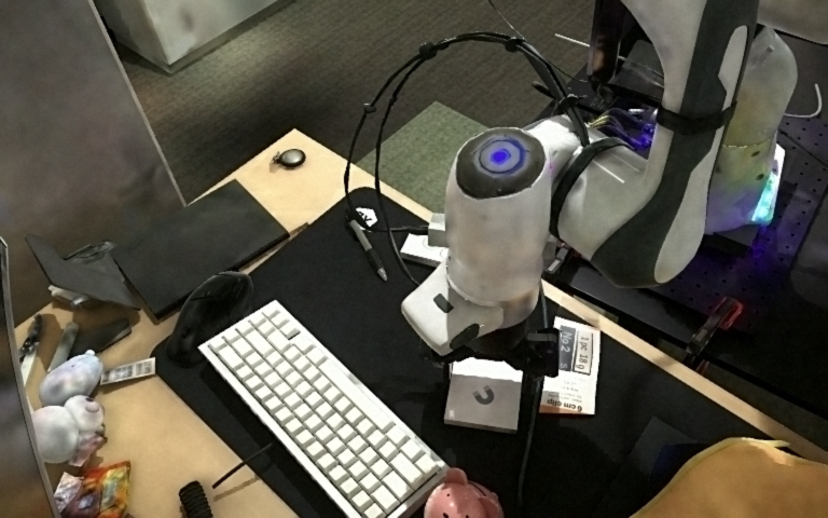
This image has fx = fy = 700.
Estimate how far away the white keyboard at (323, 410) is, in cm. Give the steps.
Real size ≈ 11.7 cm
Edges: (287, 449), (356, 377)
Apparent size = sqrt((356 - 287)^2 + (449 - 377)^2) = 100 px
Distance from the camera = focal length * real size / apparent size = 700 * 11.7 / 100 = 81.9 cm
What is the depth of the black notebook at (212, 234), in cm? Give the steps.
Real size ≈ 21.0 cm
Edges: (133, 285), (260, 204)
Apparent size = sqrt((260 - 133)^2 + (285 - 204)^2) = 151 px
Distance from the camera = focal length * real size / apparent size = 700 * 21.0 / 151 = 97.4 cm
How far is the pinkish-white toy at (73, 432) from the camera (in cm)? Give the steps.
Real size ≈ 8.2 cm
Edges: (65, 403), (84, 472)
Apparent size = sqrt((84 - 65)^2 + (472 - 403)^2) = 72 px
Distance from the camera = focal length * real size / apparent size = 700 * 8.2 / 72 = 79.7 cm
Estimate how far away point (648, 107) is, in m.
1.167
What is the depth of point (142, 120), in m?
1.069
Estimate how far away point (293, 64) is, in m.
2.544
